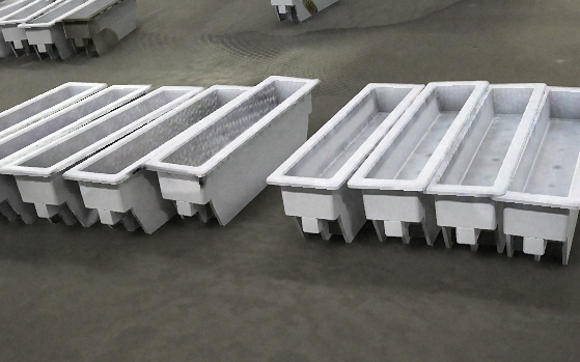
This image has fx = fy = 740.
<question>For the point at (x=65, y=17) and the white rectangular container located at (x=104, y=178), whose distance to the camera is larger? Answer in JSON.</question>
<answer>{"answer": "point at (x=65, y=17)"}</answer>
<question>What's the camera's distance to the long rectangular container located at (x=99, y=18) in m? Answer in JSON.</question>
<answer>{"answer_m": 0.702}</answer>
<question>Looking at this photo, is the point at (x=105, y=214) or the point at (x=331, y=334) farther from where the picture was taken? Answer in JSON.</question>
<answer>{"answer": "point at (x=105, y=214)"}</answer>
